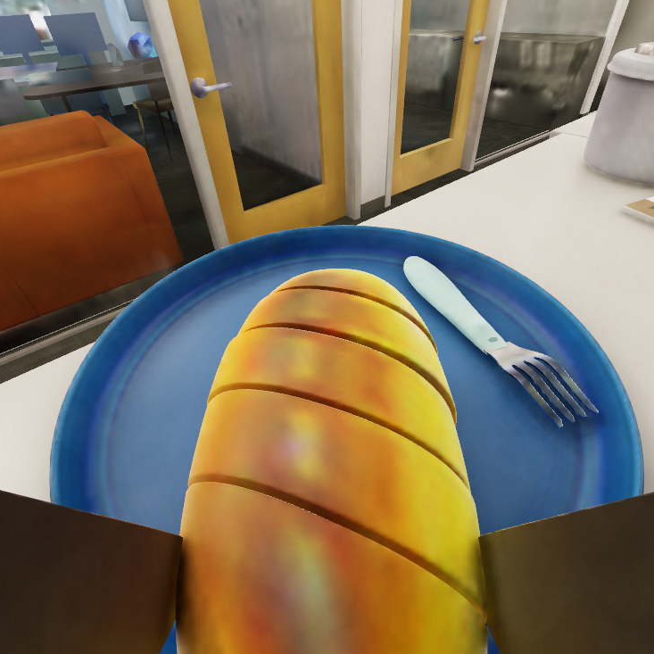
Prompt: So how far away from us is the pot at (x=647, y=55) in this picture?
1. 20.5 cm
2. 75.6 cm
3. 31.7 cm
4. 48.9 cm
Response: 3.

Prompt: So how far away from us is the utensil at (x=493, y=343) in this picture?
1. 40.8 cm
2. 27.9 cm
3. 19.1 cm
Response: 3.

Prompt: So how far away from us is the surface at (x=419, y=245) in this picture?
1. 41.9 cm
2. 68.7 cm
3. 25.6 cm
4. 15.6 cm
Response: 3.

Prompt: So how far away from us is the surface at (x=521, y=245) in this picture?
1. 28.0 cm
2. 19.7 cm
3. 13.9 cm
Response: 1.

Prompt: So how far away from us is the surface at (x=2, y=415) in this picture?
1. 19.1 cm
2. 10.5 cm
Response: 1.

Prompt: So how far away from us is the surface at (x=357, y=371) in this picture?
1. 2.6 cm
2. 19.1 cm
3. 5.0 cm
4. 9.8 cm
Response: 4.

